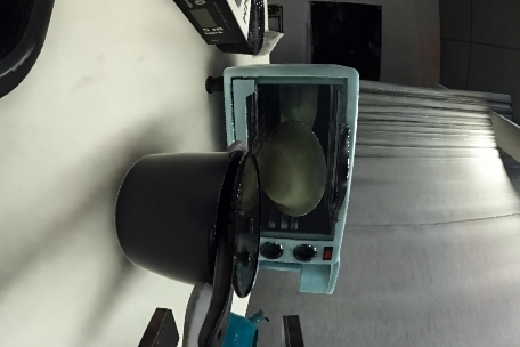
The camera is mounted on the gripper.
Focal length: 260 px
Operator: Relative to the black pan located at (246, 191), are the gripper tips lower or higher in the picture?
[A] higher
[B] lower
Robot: B
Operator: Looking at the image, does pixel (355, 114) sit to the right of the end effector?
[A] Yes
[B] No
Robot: A
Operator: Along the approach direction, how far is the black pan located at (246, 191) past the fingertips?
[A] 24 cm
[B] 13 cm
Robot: B
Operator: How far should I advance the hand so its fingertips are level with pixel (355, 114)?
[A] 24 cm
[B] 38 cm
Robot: A
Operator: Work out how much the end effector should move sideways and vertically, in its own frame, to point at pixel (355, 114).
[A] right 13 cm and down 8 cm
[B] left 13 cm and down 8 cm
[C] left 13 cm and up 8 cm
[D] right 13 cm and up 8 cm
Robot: D
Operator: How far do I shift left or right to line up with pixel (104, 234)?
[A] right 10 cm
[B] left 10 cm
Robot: B
